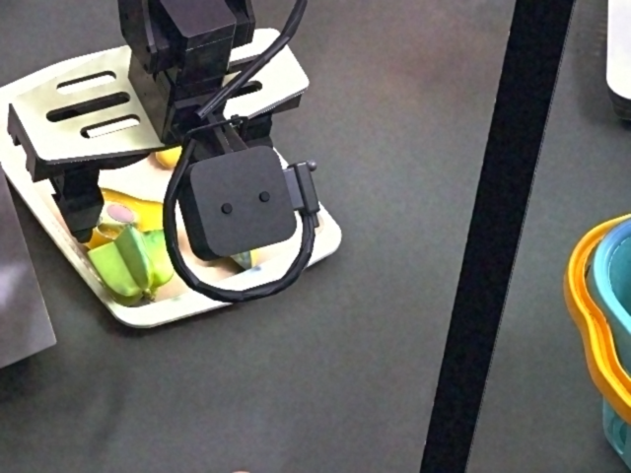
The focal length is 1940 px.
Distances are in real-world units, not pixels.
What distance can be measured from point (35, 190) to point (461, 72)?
299 millimetres

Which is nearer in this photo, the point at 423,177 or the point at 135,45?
the point at 135,45

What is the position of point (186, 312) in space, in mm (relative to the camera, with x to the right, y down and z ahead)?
(-72, 43, 1086)

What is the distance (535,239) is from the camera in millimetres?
1169

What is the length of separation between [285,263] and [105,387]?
133 millimetres

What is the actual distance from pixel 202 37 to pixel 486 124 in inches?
14.88

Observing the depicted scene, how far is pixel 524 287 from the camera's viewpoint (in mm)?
1140

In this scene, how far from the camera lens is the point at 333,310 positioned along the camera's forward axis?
1.114m

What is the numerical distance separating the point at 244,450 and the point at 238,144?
7.50 inches

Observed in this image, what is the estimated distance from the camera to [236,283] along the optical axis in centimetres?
110.5

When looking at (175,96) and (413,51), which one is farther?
(413,51)

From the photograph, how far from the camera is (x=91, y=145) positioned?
3.113 ft

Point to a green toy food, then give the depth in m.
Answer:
(145, 268), 1.072 m

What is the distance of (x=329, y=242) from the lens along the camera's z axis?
3.719 ft

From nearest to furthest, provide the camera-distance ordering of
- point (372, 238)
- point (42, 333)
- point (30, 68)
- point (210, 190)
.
point (210, 190)
point (42, 333)
point (372, 238)
point (30, 68)

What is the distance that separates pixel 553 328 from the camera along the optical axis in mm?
1119

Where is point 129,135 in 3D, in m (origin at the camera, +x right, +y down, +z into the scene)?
(-0.092, -0.050, 0.957)

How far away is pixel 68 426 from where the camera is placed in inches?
40.89
